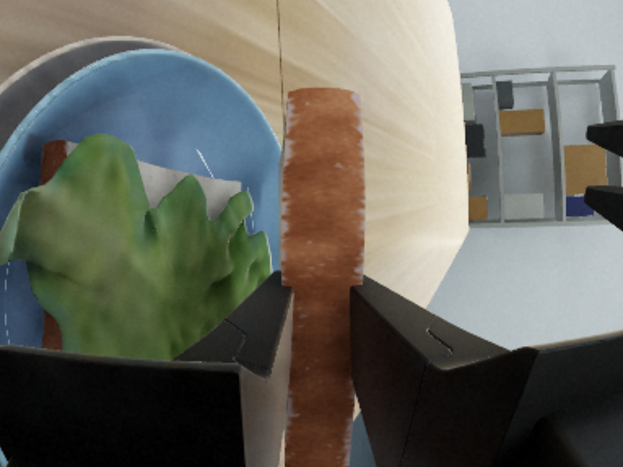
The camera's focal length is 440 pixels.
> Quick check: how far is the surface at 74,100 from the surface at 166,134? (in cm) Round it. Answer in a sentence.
The estimated distance from the surface at 166,134 to the surface at 74,100 is 6cm.
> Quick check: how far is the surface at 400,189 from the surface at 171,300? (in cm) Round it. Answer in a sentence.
The estimated distance from the surface at 171,300 to the surface at 400,189 is 55cm.
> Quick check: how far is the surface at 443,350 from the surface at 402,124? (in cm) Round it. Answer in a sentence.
The estimated distance from the surface at 402,124 to the surface at 443,350 is 67cm.
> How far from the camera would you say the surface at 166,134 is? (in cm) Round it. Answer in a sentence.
The camera's distance to the surface at 166,134 comes out to 19cm.
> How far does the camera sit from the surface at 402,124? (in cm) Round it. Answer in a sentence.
From the lens, the surface at 402,124 is about 69cm away.
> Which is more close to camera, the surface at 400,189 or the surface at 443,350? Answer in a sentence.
Checking the surface at 400,189 against the surface at 443,350, the one with less depth is the surface at 443,350.
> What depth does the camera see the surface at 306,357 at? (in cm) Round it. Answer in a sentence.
The photo places the surface at 306,357 at a depth of 10cm.
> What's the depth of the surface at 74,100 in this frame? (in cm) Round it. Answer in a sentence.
The surface at 74,100 sits 13cm from the camera.
